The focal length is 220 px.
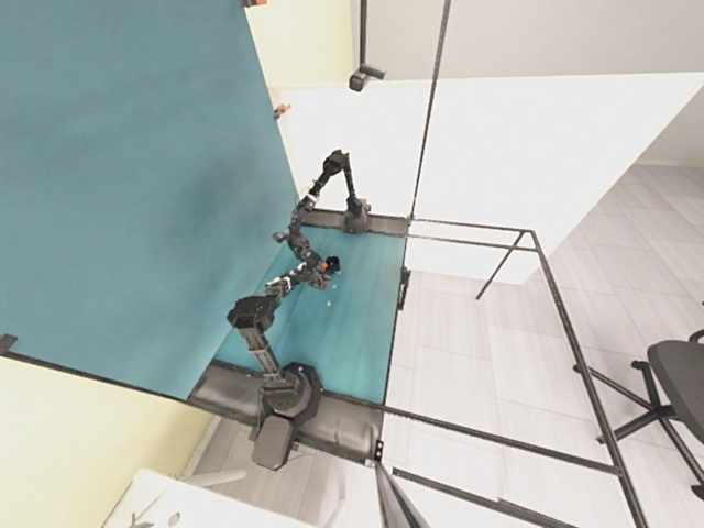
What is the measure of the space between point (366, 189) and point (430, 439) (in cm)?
157.2

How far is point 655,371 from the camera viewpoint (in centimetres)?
103.3

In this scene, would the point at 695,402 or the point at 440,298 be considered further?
the point at 440,298

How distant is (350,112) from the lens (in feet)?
3.92

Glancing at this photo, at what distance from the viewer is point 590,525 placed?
1.03 metres

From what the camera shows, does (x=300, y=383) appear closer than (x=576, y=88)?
Yes

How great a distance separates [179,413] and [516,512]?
1.41 m

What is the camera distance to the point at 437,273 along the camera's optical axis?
200.9 cm

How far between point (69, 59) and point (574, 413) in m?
2.43

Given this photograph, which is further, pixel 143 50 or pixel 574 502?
pixel 574 502

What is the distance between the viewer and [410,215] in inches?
52.99

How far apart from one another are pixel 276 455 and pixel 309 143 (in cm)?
149.6

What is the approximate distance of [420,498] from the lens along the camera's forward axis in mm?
1123

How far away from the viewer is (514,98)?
39.03 inches

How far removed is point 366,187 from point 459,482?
1.75 metres

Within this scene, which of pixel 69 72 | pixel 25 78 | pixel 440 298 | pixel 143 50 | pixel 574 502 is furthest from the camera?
pixel 440 298

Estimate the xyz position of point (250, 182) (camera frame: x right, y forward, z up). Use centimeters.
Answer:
(-45.8, 100.1, 36.9)

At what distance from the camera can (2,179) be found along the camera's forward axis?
395 mm

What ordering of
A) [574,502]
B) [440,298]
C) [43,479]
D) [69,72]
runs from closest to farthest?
[69,72], [43,479], [574,502], [440,298]

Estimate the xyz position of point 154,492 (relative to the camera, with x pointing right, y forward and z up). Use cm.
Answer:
(-60.7, 68.2, -70.1)

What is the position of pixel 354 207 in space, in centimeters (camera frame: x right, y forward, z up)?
(1.5, 123.5, 31.5)

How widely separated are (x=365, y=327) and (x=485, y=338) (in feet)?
3.78

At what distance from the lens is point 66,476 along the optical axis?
2.410ft
